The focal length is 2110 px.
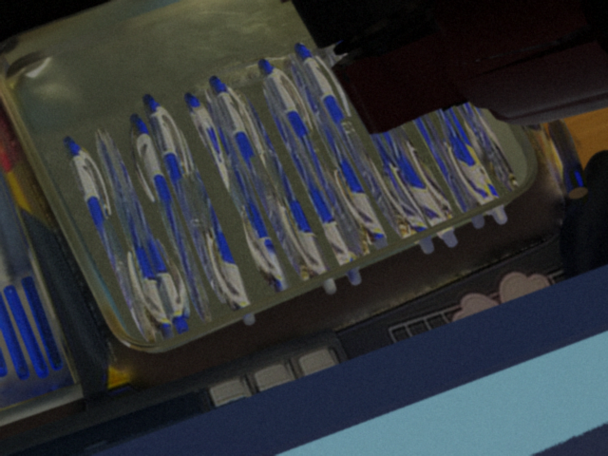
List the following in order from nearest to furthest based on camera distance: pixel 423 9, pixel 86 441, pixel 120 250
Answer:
pixel 423 9 < pixel 86 441 < pixel 120 250

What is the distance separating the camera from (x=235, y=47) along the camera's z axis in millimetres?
1192

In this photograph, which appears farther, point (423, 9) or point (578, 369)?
point (423, 9)

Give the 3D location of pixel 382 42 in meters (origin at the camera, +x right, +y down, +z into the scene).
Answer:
(0.031, -0.072, 0.821)

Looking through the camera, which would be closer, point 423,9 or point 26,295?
point 423,9

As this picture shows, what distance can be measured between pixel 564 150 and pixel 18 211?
29.9cm

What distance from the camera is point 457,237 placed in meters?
1.135

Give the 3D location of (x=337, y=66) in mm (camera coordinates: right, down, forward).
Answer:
(14, -65, 845)

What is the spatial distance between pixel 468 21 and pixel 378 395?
0.466 ft

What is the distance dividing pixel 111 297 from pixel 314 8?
1.105 ft

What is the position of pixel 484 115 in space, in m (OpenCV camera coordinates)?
(0.099, -0.062, 1.158)

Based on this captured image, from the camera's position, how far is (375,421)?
0.694m

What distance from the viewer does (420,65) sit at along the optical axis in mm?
801

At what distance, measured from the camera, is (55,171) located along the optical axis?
115.3 cm

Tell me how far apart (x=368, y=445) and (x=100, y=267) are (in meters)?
0.429

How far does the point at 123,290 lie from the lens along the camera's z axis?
111.0 centimetres

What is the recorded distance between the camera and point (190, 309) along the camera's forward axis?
1113 millimetres

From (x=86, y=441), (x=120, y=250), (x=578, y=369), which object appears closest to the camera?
(x=578, y=369)

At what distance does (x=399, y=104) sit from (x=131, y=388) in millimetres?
330

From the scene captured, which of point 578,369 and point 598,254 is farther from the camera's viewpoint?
point 598,254

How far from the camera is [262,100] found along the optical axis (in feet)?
3.854

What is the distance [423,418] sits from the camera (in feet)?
2.346

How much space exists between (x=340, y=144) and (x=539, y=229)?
11.7cm
